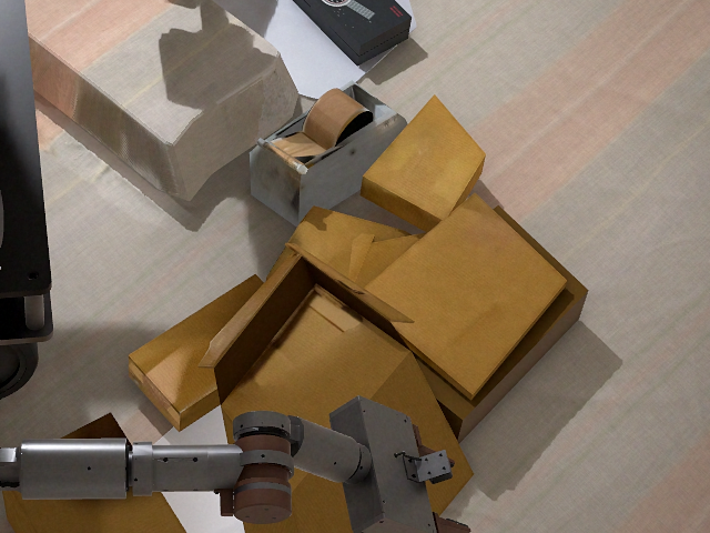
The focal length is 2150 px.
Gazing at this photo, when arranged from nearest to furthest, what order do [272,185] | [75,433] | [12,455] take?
[12,455] < [75,433] < [272,185]

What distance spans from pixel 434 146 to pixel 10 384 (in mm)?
640

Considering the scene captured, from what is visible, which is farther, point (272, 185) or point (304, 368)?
point (272, 185)

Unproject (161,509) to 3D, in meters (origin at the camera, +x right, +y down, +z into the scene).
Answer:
(-0.216, 0.270, 2.390)

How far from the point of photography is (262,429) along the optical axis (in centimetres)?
206.9

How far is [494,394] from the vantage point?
102.89 inches

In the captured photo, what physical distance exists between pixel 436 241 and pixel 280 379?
12.32 inches

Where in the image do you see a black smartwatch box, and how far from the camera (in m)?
(394,39), 2.954 m

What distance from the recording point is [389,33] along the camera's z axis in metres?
2.934

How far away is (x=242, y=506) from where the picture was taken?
6.675ft

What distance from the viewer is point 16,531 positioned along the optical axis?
248.5cm

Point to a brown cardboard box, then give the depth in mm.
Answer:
(459, 280), 2659 mm

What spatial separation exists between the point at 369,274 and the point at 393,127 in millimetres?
223

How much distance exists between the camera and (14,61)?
7.851ft

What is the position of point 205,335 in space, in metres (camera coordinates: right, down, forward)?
(-0.182, 0.085, 2.617)

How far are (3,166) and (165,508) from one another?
420 millimetres

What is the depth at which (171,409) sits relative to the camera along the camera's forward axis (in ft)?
8.430

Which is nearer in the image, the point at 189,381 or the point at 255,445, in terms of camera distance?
the point at 255,445

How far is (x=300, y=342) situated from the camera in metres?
2.533
